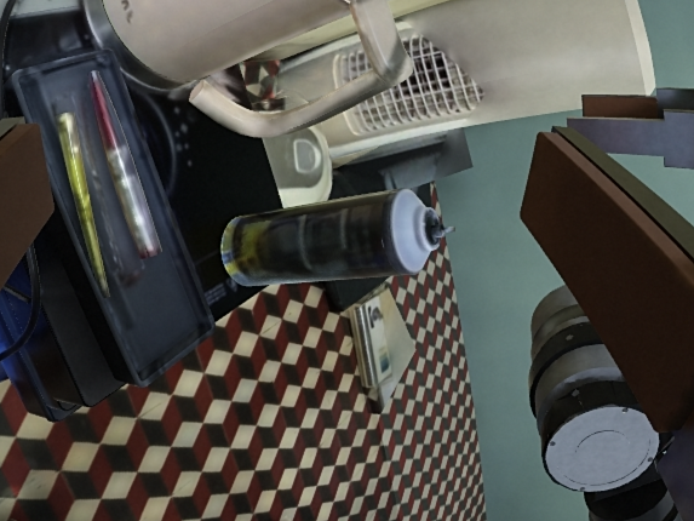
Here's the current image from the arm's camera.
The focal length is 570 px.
the surface at (101, 383) depth from viewpoint: 39.7 centimeters
Distance (the yellow screwdriver located at (66, 120), the spray can located at (309, 234)): 21.4 centimeters
the yellow screwdriver located at (66, 120) depth (from camera): 35.2 centimeters
range to the spray can located at (309, 234): 46.6 centimeters
the surface at (586, 152) distance from viewpoint: 7.4 centimeters
the surface at (314, 176) depth estimate: 135.8 centimeters
depth to the surface at (86, 146): 38.1 centimeters
